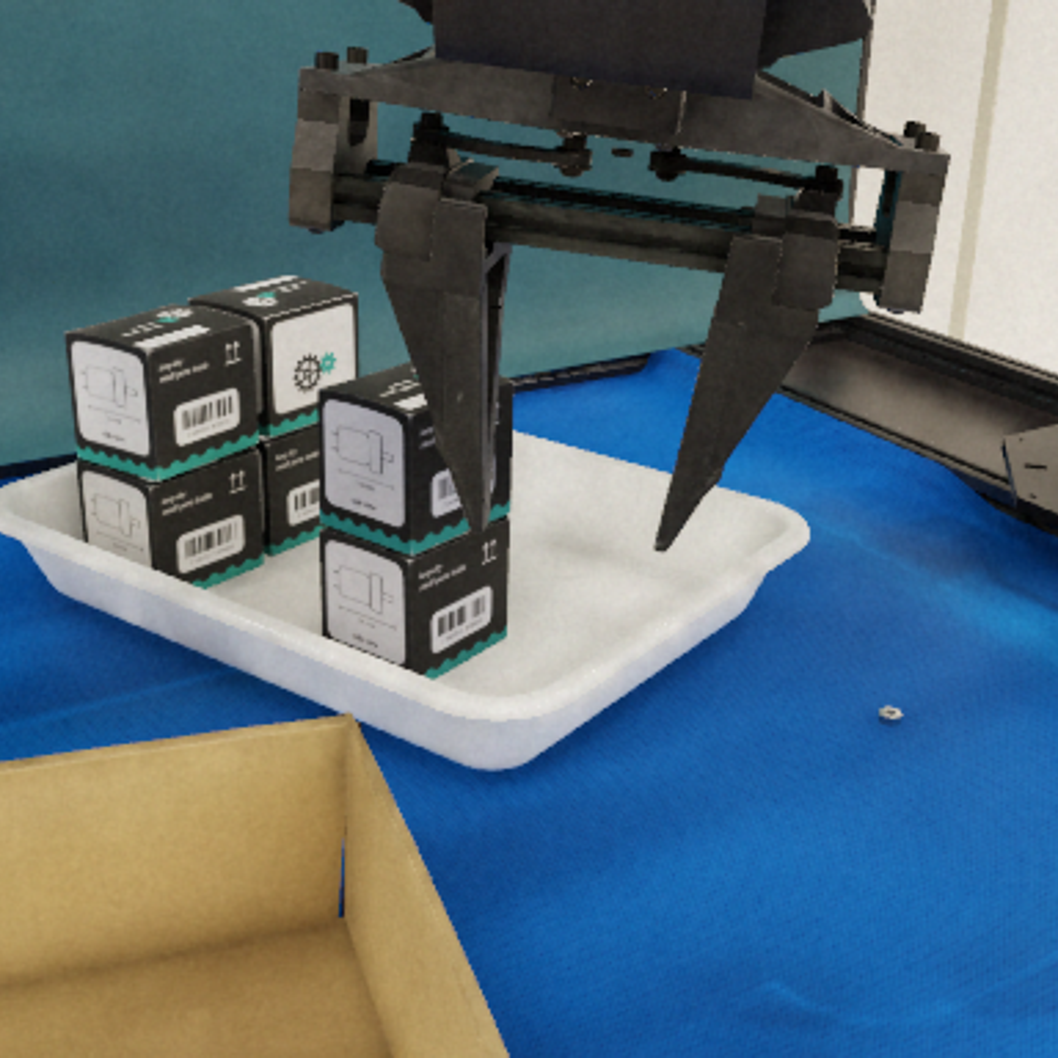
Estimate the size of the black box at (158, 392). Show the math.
Actual span ≈ 7.4 cm
Opposite edges: (71, 402), (255, 383)
Span in pixels = sqrt((255 - 71)^2 + (402 - 383)^2) = 185 px
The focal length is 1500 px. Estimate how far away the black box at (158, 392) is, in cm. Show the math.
Distance = focal length * actual span / span in pixels = 1500 * 7.4 / 185 = 60.0 cm
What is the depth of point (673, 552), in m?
0.669
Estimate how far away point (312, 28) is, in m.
0.788
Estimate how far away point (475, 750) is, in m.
0.510
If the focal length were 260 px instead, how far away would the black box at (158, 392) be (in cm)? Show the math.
Distance = focal length * actual span / span in pixels = 260 * 7.4 / 185 = 10.4 cm
